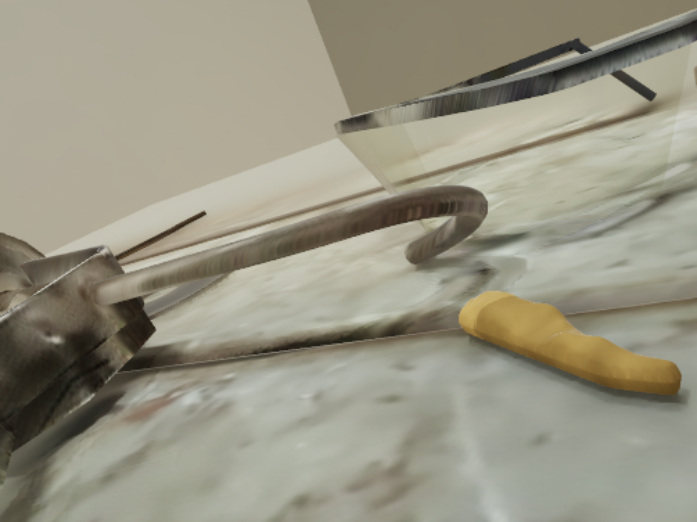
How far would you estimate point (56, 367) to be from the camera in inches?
5.98

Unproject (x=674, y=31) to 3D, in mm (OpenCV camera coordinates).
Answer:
(75, -52, 128)

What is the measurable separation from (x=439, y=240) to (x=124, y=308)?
0.099 metres

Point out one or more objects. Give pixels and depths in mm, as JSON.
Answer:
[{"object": "clear safety glasses", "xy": [553, 136], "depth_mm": 141}]

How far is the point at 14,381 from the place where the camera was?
0.142 m

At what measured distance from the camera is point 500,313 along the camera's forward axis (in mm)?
108

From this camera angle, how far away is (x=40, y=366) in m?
0.149

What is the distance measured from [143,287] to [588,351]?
0.391 feet

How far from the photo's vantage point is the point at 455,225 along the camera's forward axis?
15.3cm

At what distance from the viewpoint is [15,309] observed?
149 millimetres

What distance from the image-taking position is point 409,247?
0.586ft

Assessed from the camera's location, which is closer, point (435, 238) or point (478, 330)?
point (478, 330)

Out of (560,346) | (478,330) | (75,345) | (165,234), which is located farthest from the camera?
(165,234)

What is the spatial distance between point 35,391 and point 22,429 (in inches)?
0.49

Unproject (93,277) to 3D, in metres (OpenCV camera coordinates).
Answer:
(-0.075, 0.005, 0.172)

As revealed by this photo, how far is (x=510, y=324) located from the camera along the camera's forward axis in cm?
10.5

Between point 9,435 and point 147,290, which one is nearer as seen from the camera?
point 9,435
